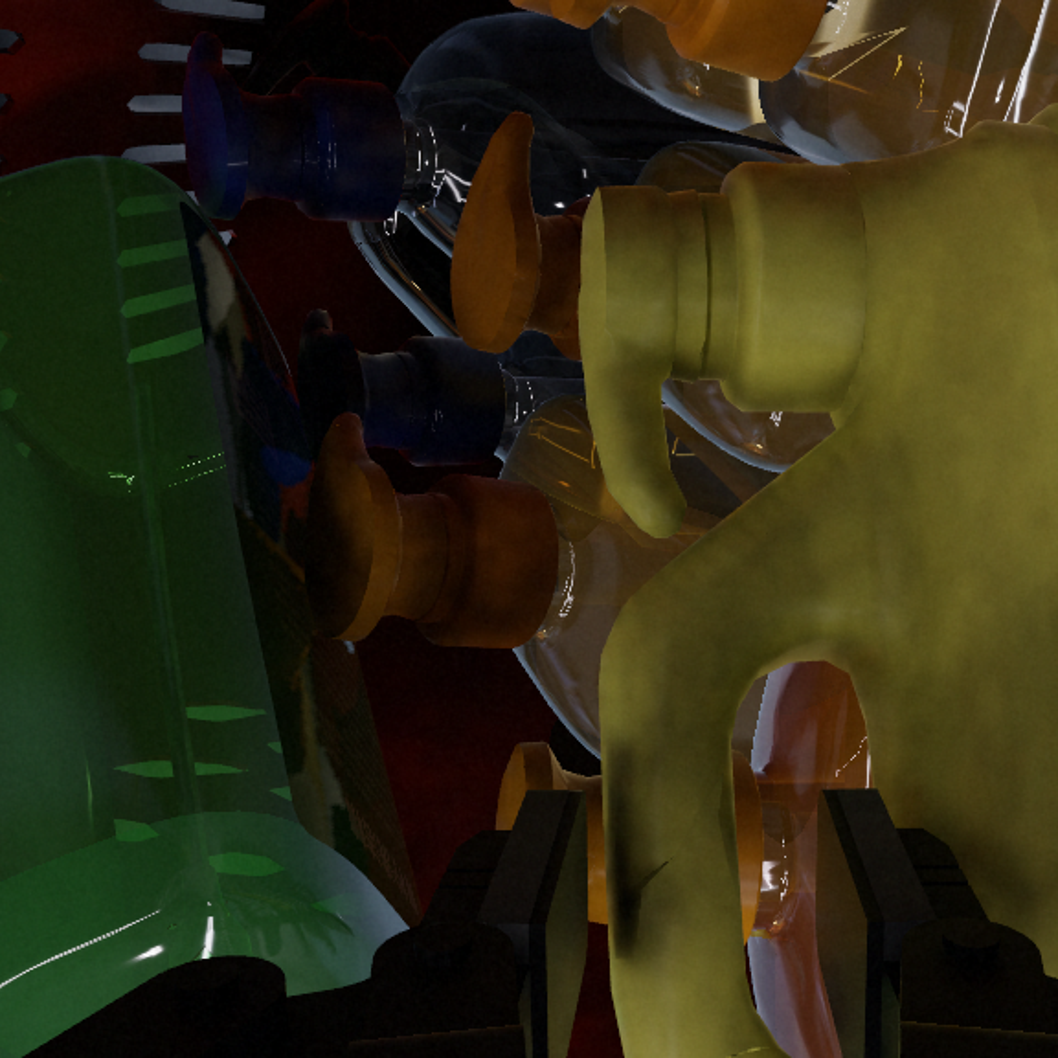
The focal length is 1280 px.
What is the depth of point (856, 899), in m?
0.126
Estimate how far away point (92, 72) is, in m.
0.337
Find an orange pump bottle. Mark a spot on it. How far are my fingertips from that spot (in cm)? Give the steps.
Where the fingertips would meet: pixel (702, 887), depth ≈ 15.1 cm
Orange pump bottle: pixel (509, 258), depth ≈ 25.5 cm
Forward = object depth − fingertip depth = 25.5 − 15.1 = 10.4 cm
Right of the fingertips ≈ -3.9 cm
Down from the fingertips ≈ -9.6 cm
Total distance = √(forward² + right² + down²) = √(10.4² + (-3.9)² + (-9.6)²) = 14.7 cm
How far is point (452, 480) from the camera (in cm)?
26.2
